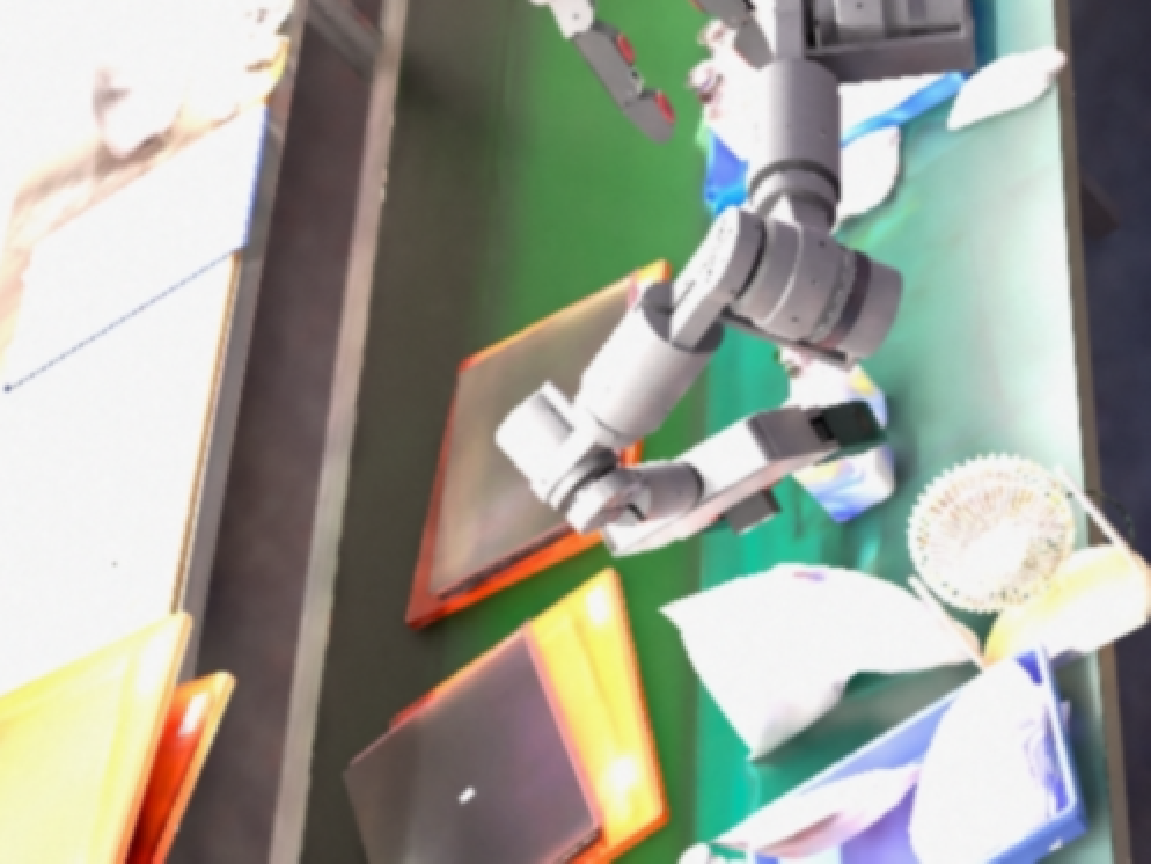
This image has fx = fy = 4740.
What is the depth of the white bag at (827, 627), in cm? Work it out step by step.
Real size: about 18.7 cm
Edges: (704, 684), (905, 592)
Size in the image = sqrt((905 - 704)^2 + (684 - 592)^2) = 221 px
Depth = focal length * real size / size in the image = 4740 * 18.7 / 221 = 401.1 cm
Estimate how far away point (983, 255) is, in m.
4.414
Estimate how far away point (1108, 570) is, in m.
3.932
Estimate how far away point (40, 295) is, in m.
4.544
